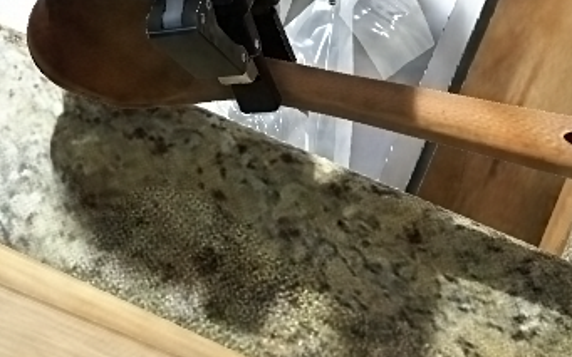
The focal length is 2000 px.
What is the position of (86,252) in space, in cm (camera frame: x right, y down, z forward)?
(-10.6, 3.9, 105.8)

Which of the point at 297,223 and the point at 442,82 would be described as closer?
the point at 297,223

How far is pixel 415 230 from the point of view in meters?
1.080

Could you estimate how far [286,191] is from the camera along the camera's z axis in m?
1.082

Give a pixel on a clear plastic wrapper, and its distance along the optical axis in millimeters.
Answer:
(376, 19), 1242 millimeters

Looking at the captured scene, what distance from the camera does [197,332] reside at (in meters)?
1.047

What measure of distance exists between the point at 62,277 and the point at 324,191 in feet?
0.497

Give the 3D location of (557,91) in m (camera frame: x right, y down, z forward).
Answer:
(0.281, -0.090, 2.077)

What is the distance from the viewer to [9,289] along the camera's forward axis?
39.82 inches

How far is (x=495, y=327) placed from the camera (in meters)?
1.063

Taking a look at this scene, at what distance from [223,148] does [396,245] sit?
0.108m

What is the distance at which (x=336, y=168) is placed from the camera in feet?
3.583

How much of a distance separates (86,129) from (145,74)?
6.2 cm

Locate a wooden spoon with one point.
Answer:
(547, 146)

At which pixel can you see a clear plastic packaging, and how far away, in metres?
[329, 15], 1.245 metres

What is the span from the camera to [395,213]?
1083mm

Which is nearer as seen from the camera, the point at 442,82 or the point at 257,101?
the point at 257,101

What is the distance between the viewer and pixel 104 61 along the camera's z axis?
104.1 centimetres

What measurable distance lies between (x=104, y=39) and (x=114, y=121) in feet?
0.196
